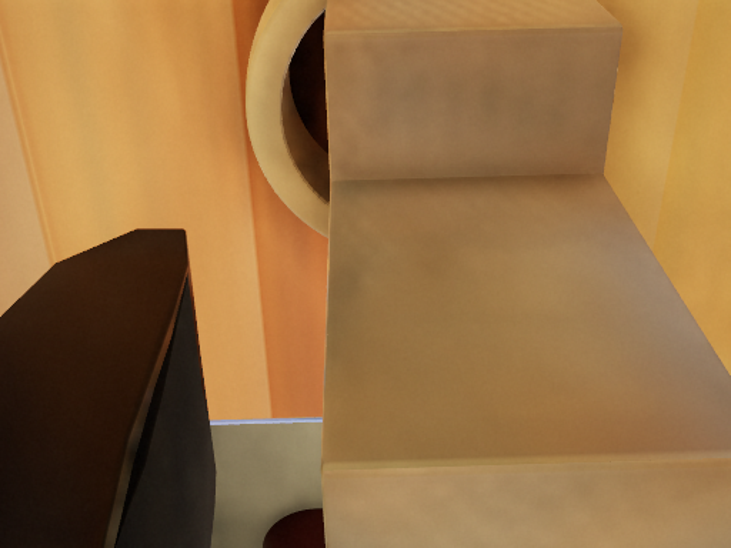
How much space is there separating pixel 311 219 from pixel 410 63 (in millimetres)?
30

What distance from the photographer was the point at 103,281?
0.062 metres

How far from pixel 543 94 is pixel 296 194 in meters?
0.034

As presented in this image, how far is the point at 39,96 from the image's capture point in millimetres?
112

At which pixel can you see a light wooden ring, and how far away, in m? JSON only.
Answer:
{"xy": [300, 193], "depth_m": 0.103}

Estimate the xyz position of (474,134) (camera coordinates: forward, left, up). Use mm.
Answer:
(84, -11, 14)

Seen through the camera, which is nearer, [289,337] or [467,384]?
[467,384]

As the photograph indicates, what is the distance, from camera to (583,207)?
8.0 centimetres

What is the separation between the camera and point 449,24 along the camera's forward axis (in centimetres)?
8.0

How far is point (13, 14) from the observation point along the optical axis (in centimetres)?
10.7

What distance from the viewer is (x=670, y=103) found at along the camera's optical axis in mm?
115

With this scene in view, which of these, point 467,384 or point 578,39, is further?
point 578,39

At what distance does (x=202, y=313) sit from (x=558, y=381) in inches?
3.26

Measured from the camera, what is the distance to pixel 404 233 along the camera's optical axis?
0.250 feet

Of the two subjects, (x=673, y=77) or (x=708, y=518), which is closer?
(x=708, y=518)

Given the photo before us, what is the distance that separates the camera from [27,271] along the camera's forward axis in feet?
0.414

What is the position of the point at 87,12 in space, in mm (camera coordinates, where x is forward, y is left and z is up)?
(107, 35, 33)
